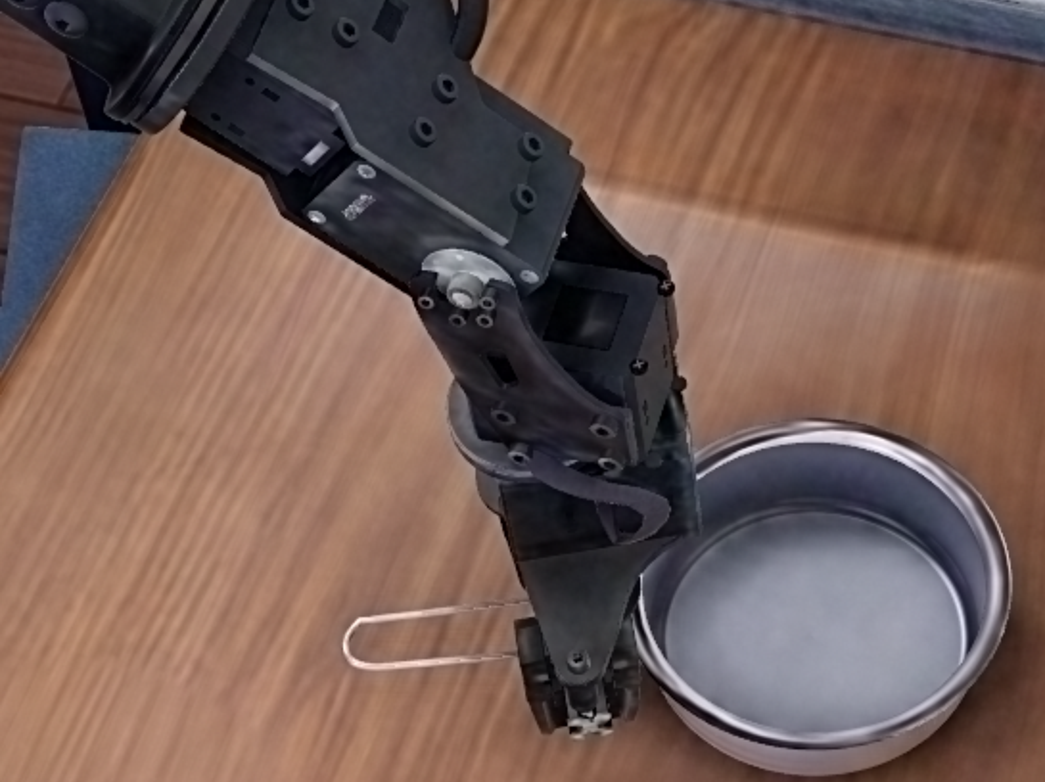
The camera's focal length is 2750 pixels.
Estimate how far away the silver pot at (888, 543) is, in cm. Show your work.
Real span ≈ 9.9 cm
Edge pixels: (752, 764), (897, 433)
Apparent span = √((897 − 752)² + (764 − 433)²) = 361 px
Distance = focal length × real span / apparent span = 2750 × 9.9 / 361 = 75.4 cm
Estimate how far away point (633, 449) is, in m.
0.600
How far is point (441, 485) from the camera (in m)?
0.768
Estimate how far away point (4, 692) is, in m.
0.739
